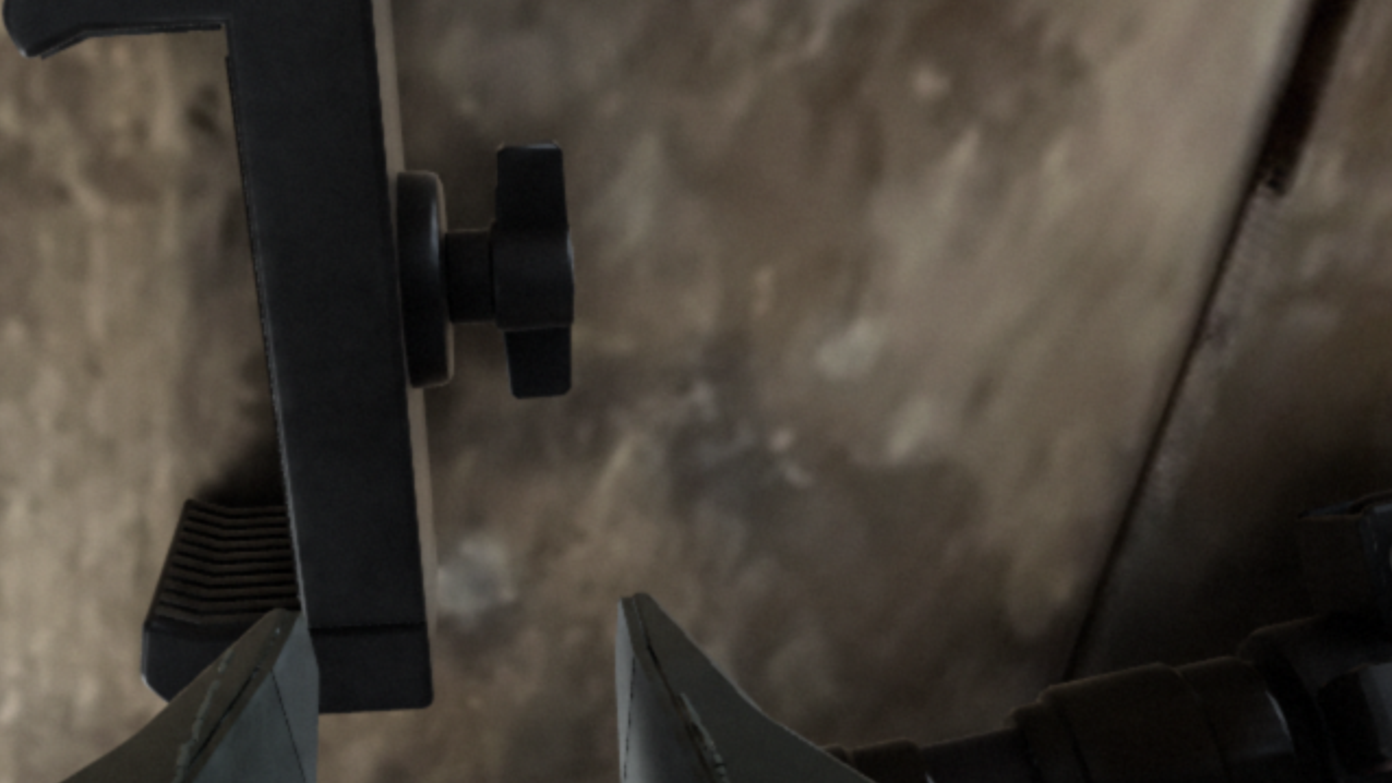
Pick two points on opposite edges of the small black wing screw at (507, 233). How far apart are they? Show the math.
Actual span: about 2.8 cm
Endpoints: (503, 142), (515, 396)
Span in pixels = sqrt((515 - 503)^2 + (396 - 142)^2) = 254 px
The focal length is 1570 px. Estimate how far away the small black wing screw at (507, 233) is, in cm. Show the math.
Depth = focal length * actual span / span in pixels = 1570 * 2.8 / 254 = 17.3 cm
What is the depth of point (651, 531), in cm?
20.1
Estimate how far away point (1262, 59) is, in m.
0.18
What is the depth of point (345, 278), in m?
0.15
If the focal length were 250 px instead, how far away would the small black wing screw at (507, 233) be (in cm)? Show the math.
Depth = focal length * actual span / span in pixels = 250 * 2.8 / 254 = 2.8 cm
